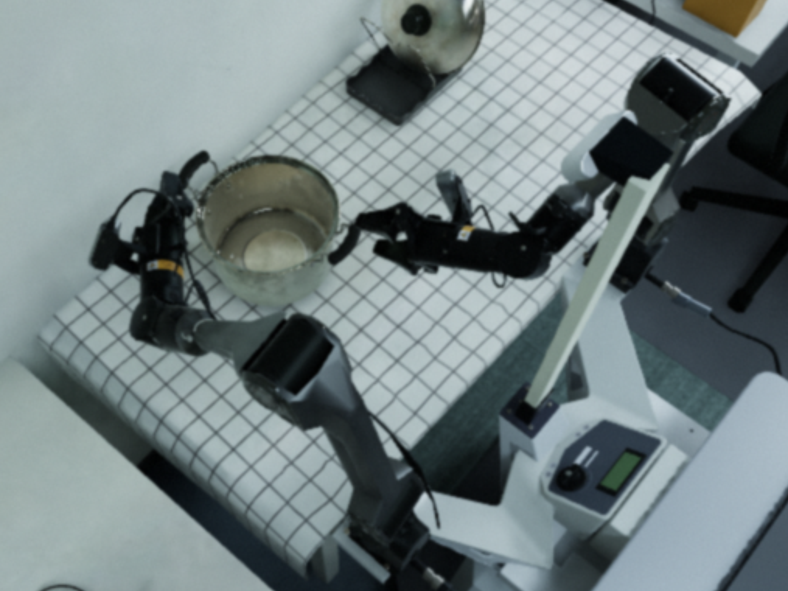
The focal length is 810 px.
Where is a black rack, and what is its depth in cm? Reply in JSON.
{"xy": [389, 90], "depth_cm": 153.2}
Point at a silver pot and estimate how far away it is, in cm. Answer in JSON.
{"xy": [268, 227], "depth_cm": 141.0}
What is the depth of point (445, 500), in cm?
123.2
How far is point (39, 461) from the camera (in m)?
1.242
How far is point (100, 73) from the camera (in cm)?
109.7
